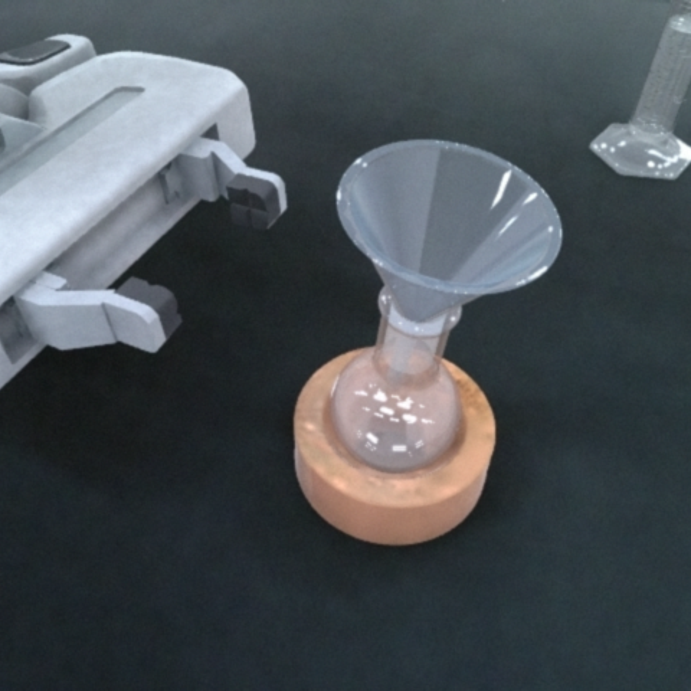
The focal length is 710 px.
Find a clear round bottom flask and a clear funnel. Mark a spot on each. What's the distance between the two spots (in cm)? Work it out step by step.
Clear round bottom flask: pixel (386, 395), depth ≈ 25.2 cm
Clear funnel: pixel (402, 215), depth ≈ 22.7 cm
Difference across the image ≈ 5.9 cm
Depth difference = 25.2 − 22.7 = 2.5 cm
Total distance = √(difference across the image² + depth difference²) = √(5.9² + 2.5²) = 6.4 cm
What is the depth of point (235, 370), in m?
0.34
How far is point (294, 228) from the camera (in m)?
0.41
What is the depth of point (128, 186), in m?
0.27
